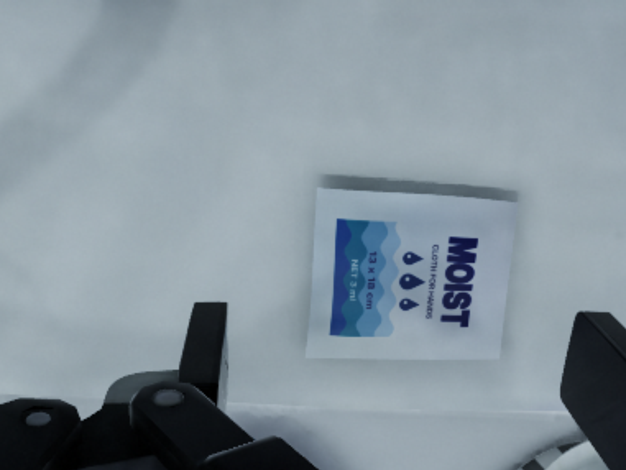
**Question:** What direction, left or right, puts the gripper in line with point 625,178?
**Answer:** Pretty sure it's right.

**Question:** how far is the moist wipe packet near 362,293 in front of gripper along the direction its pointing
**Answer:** Around 51 millimeters forward.

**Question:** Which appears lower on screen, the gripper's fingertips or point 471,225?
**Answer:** The gripper's fingertips are lower in the frame.

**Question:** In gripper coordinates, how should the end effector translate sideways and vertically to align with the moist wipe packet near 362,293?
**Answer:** It's 1 millimeter right and 12 millimeters down.

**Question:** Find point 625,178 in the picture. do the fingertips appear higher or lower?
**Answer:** In the picture, the fingertips appear lower than point 625,178.

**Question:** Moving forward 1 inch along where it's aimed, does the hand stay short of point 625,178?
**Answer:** yes

